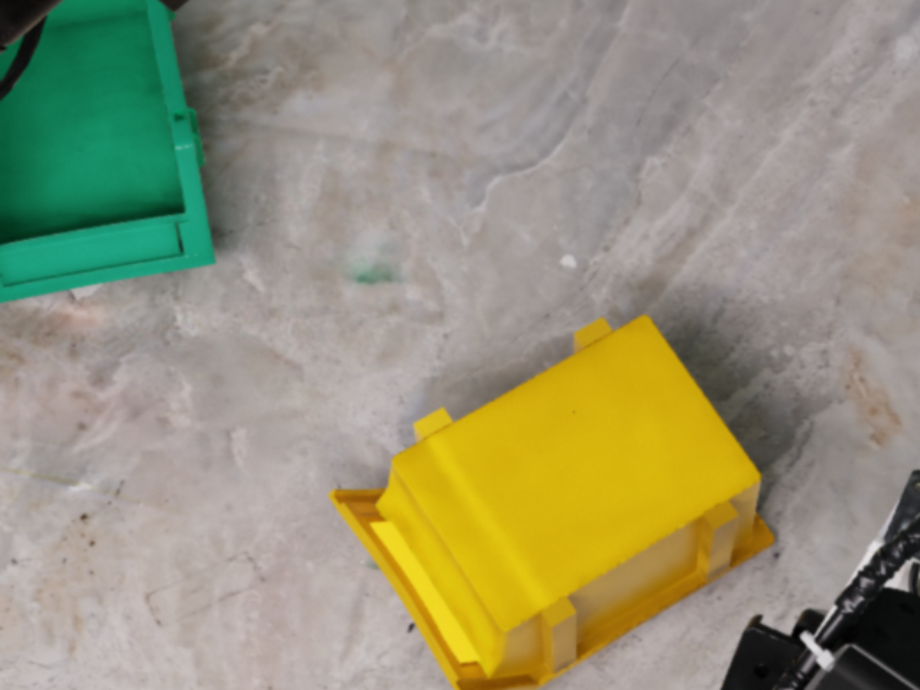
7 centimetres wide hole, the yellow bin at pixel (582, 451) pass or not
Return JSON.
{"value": false}
